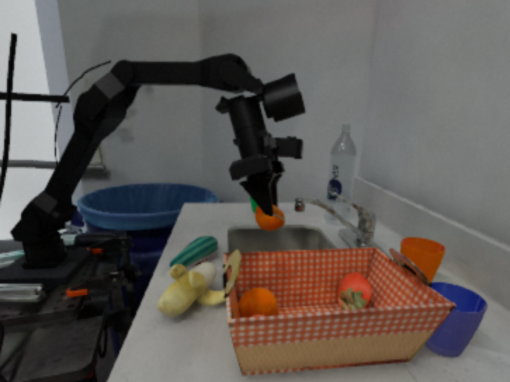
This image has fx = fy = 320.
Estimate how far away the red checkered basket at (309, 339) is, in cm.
39.7
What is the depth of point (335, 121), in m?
1.213
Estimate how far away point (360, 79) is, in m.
1.122
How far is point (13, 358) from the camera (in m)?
0.479
